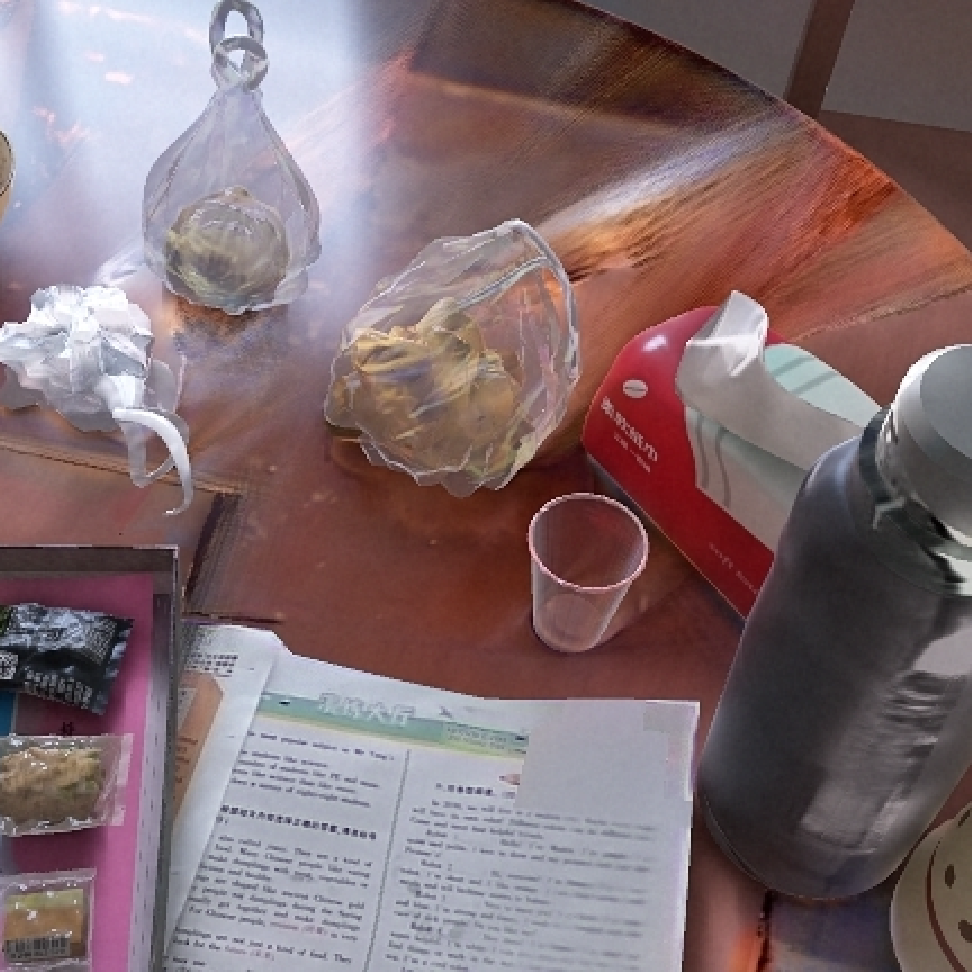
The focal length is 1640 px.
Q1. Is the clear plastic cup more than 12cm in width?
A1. No.

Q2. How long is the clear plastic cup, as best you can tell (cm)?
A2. 8.3

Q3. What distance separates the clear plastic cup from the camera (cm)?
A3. 85.8

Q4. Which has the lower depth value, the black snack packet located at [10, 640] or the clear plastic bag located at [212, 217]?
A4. black snack packet

